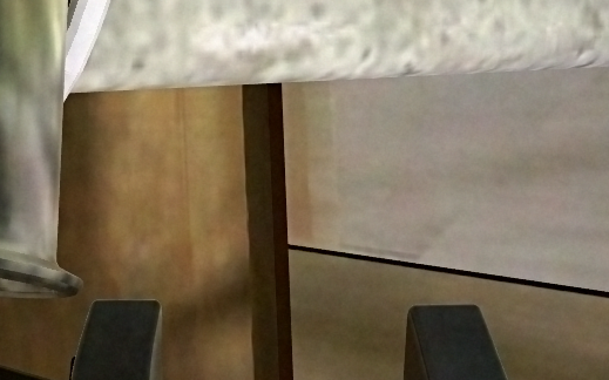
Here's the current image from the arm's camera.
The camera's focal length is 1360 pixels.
the surface at column 224, row 128 depth (from camera):
1.41 meters.
camera range to the surface at column 320, row 374:
1.28 meters.
deeper object, the surface at column 225, row 222 vs the surface at column 1, row 102:
The surface at column 225, row 222.
sensor-to-surface at column 600, row 230 distance:
1.00 meters.
the surface at column 26, row 136 depth from viewpoint:
0.17 meters.
the surface at column 49, row 362 depth from viewpoint:
1.30 meters.
the surface at column 1, row 102 ↔ the surface at column 600, row 230 distance:
0.88 meters.
3D dist the surface at column 320, row 374 to the surface at column 224, row 128:
0.29 meters.
